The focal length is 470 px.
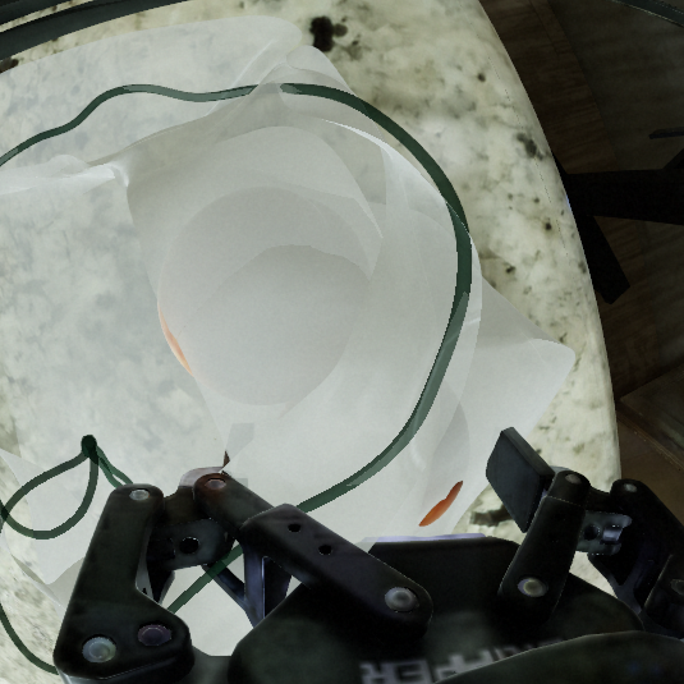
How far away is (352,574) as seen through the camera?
0.243ft

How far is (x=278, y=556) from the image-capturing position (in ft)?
0.27

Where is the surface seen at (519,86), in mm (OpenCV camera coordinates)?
(76, -108, 167)

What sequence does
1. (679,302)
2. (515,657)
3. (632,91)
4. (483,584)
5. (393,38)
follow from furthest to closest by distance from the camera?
(679,302)
(632,91)
(393,38)
(483,584)
(515,657)

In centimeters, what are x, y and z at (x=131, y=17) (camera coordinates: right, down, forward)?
(-7.9, -13.6, 14.4)

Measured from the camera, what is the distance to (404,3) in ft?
0.50

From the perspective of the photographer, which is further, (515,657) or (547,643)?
(547,643)

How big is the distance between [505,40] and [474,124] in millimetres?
1105

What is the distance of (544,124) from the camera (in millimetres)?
1025

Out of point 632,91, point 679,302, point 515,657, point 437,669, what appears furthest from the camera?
point 679,302

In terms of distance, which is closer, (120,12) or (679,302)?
(120,12)

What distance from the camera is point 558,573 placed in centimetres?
7.5

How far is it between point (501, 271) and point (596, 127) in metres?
1.18

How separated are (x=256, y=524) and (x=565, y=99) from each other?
1.29 m

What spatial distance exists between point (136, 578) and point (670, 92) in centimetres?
159.3

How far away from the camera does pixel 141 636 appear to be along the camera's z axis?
0.193ft

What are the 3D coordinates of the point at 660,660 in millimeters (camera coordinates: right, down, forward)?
(37, 33, 34)

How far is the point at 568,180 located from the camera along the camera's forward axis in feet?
2.92

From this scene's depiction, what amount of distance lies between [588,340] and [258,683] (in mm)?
196

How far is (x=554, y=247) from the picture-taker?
0.602 ft

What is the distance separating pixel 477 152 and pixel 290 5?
0.09 m

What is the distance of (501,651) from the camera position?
0.06 meters

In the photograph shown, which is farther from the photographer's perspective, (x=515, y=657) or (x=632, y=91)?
(x=632, y=91)
